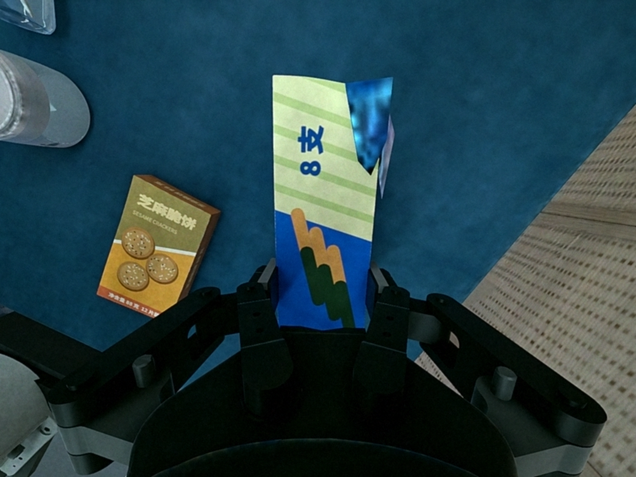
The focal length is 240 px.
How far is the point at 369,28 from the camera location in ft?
0.749

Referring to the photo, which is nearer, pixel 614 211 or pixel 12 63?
pixel 12 63

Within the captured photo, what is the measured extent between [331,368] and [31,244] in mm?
413

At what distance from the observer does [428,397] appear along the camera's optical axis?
0.061 meters

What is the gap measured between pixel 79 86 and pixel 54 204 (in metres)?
0.134

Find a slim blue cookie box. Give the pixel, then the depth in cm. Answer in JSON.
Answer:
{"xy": [336, 155], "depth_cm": 12.1}

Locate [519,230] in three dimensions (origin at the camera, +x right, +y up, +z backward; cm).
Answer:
(22.8, 0.9, -27.5)

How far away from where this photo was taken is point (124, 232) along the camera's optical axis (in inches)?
10.11

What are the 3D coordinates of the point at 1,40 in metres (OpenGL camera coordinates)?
(-0.309, 0.193, -0.236)

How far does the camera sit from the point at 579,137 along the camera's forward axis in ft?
0.816

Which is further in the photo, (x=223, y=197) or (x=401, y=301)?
(x=223, y=197)

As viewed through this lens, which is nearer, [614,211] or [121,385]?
[121,385]

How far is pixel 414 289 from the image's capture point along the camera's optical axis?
29.5 centimetres

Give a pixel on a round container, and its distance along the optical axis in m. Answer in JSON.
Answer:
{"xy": [50, 95], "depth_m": 0.211}

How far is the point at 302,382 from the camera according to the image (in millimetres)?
64

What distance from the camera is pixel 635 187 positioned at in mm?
560

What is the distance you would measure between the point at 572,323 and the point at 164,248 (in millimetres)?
828

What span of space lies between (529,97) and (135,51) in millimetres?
390

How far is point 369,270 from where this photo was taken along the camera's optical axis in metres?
0.137
